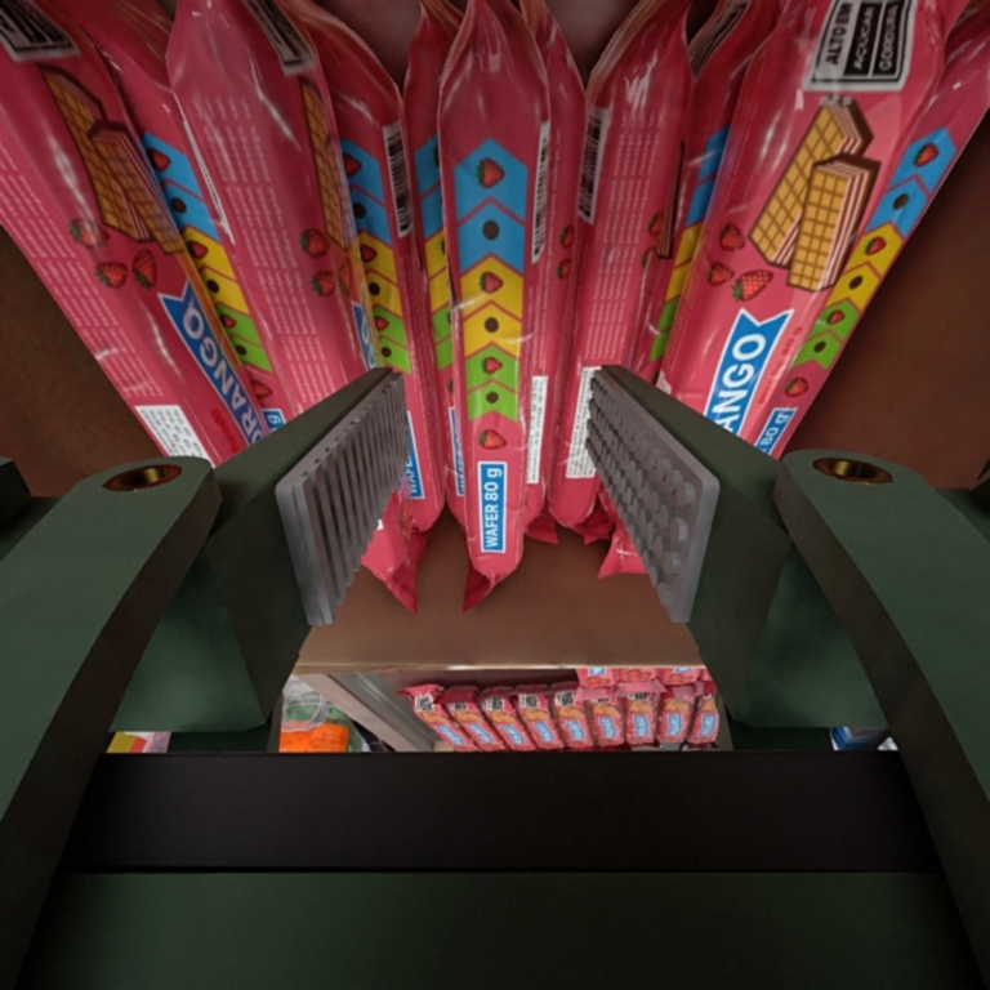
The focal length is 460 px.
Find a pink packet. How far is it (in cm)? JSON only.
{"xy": [236, 97], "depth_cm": 9.8}
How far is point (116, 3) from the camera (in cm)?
13.0
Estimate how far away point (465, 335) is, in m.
0.139
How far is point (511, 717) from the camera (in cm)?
57.1
